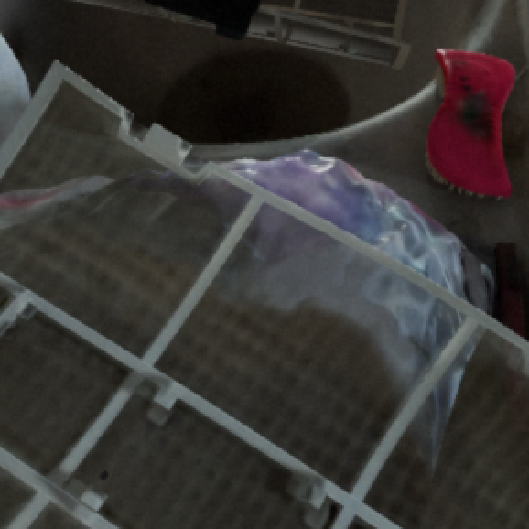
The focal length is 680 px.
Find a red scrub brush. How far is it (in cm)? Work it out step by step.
Location: (473, 158)
Endpoints: (432, 122), (501, 125)
Span in the image = √((501 − 432)² + (125 − 122)²) = 69 px
Actual span ≈ 3.9 cm
Depth = focal length × actual span / span in the image = 680 × 3.9 / 69 = 38.4 cm
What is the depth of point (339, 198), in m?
0.320
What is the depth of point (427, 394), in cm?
26.5
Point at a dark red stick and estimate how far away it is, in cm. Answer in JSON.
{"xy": [507, 280], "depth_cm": 35.5}
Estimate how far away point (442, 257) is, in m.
0.326
